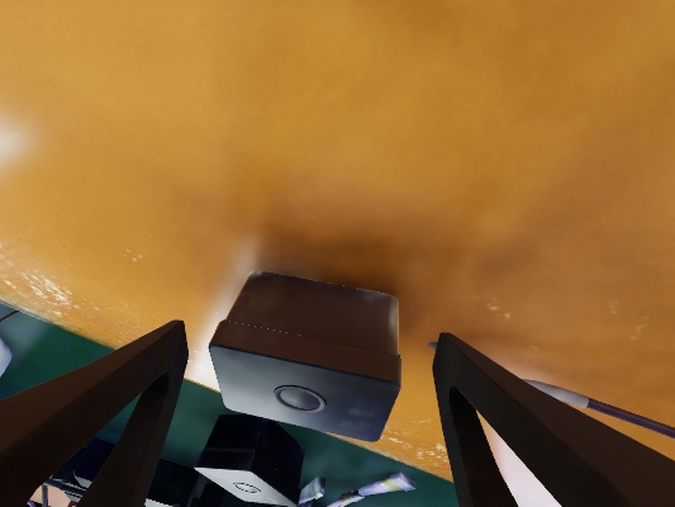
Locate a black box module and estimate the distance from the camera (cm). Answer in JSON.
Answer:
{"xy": [285, 358], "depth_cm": 10.1}

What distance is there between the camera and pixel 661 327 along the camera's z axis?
4.48 inches

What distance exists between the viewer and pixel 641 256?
0.099 m

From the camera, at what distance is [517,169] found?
0.290 ft

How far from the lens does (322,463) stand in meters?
0.256

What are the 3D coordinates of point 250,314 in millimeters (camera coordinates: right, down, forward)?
(-26, 18, 112)

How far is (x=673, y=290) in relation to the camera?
104 mm

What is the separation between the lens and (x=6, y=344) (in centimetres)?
21.6

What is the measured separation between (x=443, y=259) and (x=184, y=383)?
163mm

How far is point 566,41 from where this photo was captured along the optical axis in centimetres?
7.1

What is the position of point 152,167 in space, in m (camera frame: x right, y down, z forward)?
(-0.050, -0.023, 0.103)

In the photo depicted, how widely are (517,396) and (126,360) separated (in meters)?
0.077

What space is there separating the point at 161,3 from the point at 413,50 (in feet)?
0.165

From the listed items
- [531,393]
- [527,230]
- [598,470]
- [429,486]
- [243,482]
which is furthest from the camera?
[429,486]

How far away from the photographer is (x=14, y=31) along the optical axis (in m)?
0.082

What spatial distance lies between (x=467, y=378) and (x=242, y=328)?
59mm

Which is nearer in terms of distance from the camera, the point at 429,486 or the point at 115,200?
the point at 115,200

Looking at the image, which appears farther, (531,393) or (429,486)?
(429,486)
